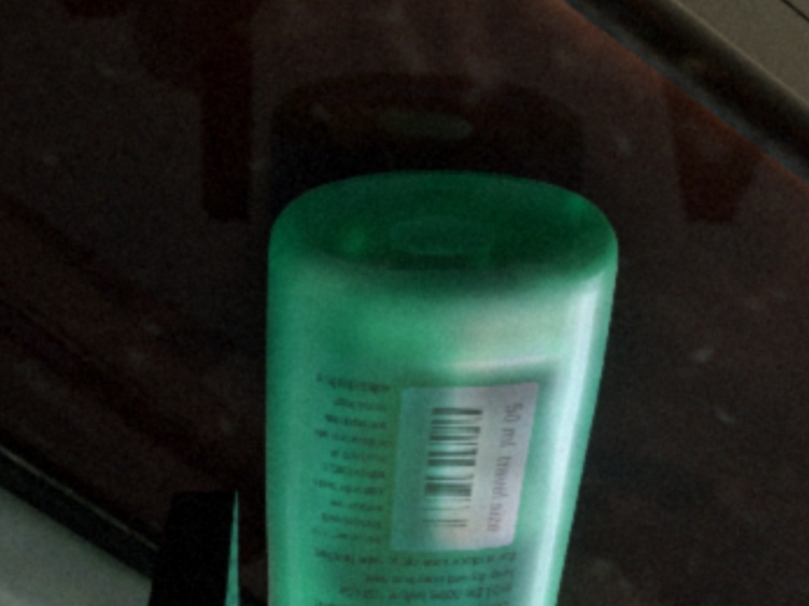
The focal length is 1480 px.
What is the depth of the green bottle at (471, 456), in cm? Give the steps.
Real size ≈ 3.9 cm
Edges: (265, 450), (584, 460)
Size in pixels = √((584 - 265)² + (460 - 450)²) = 319 px
Depth = focal length · real size / size in pixels = 1480 · 3.9 / 319 = 18.1 cm
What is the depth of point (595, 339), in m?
0.17
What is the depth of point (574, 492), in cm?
18.8
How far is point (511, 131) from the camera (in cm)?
17.3
